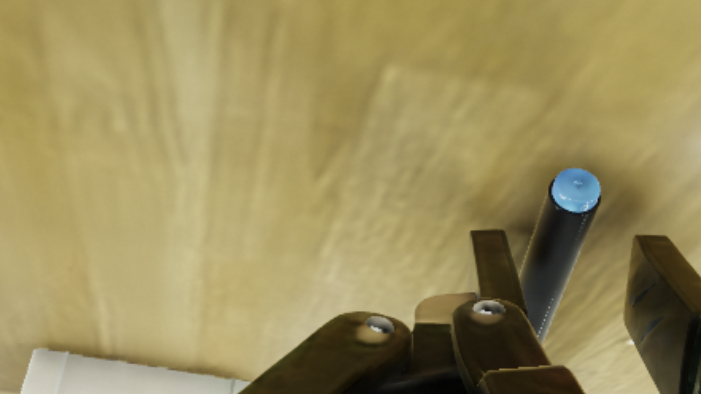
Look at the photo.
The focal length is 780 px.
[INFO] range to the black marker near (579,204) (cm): 14.2
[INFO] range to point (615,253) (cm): 17.5
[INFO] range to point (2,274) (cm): 20.1
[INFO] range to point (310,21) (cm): 12.2
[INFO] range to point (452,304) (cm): 13.8
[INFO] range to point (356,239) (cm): 17.6
